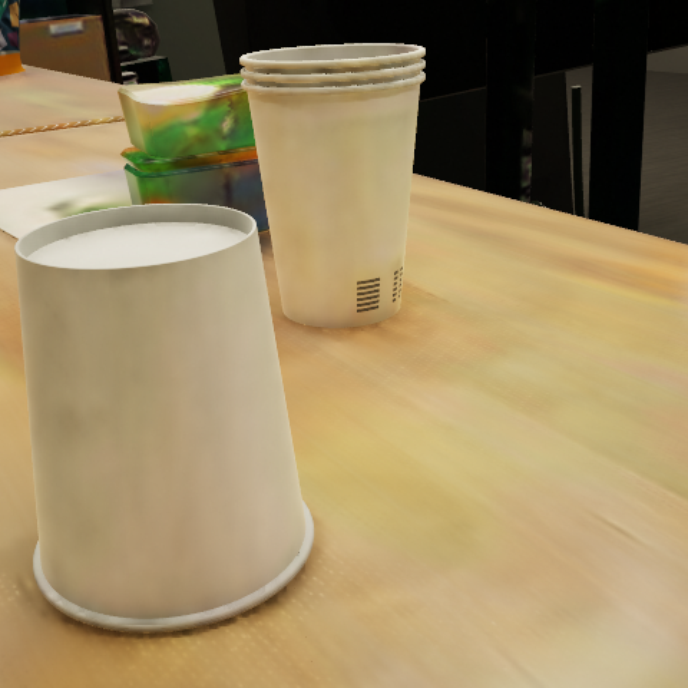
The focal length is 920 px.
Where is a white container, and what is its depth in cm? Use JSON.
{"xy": [344, 242], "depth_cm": 38.2}
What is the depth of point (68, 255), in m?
0.224
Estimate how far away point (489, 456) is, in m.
0.293
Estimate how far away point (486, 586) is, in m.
0.232
